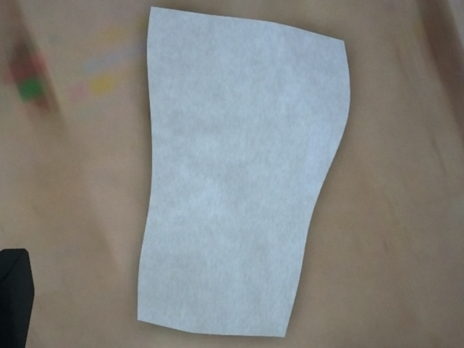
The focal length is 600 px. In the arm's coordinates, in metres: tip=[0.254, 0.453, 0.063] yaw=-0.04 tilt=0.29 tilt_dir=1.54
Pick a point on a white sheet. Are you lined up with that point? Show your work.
White sheet: pixel (251, 149)
Where the gripper would land: (232, 213)
Gap right in the image ≈ 0.006 m
Gap up in the image ≈ 0.021 m
Image right, in the arm's axes = (cos(yaw), sin(yaw)) = (cos(-0.04), sin(-0.04)) = (0.999, -0.040)
Image up, in the arm's axes = (-sin(yaw), cos(yaw)) = (0.040, 0.999)
Move = gap right * image right + gap up * image up = 0.006 * (0.999, -0.040) + 0.021 * (0.040, 0.999) = (0.007, 0.021) m
Goal = tip + move = (0.254, 0.453) + (0.007, 0.021) = (0.261, 0.474) m
Distance to move = sqrt(0.007^2 + 0.021^2) = 0.022 m
Lined up (within 0.02 m)? 0.022 >= 0.02, so no
